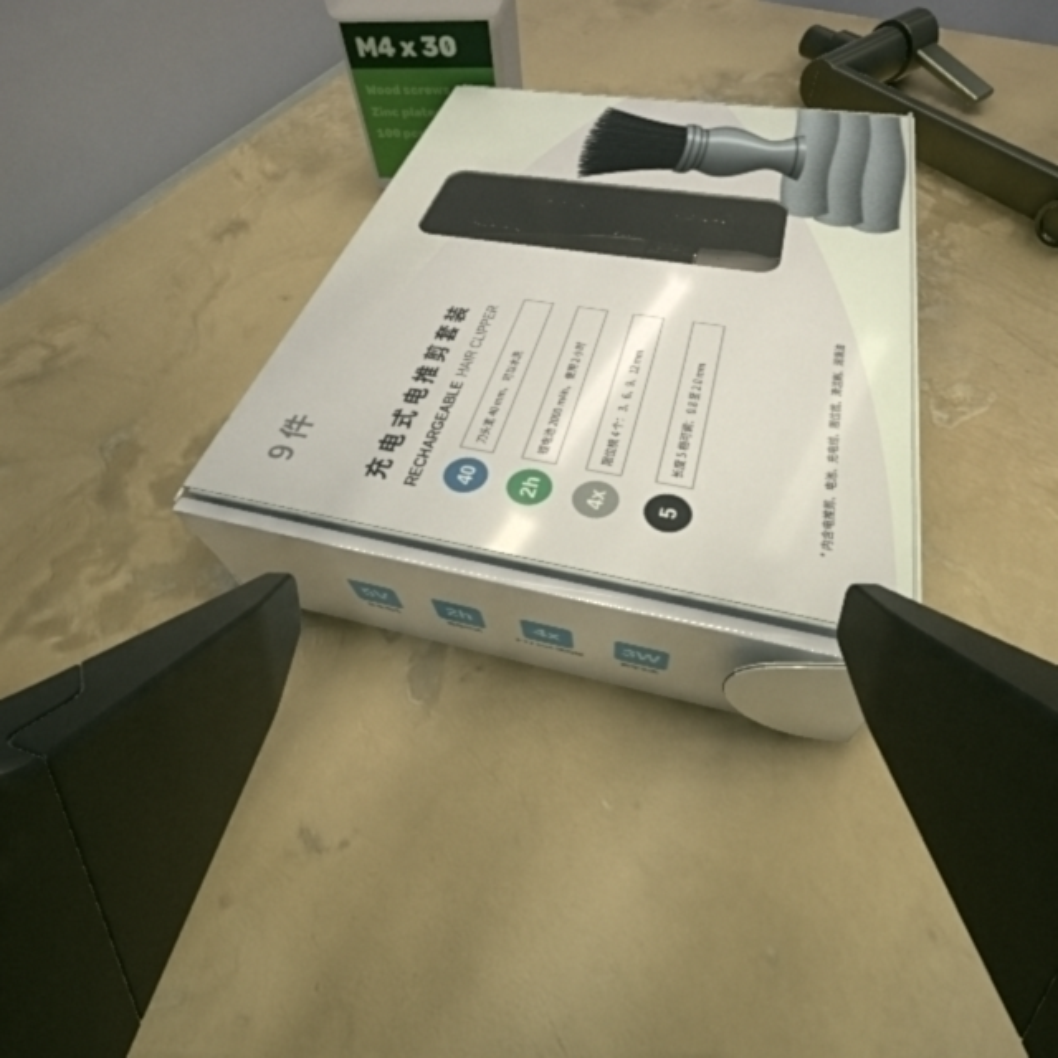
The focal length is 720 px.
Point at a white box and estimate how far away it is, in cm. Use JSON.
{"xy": [427, 450], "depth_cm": 22.5}
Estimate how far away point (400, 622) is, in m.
0.249
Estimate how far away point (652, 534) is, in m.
0.201
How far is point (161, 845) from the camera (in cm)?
7.8
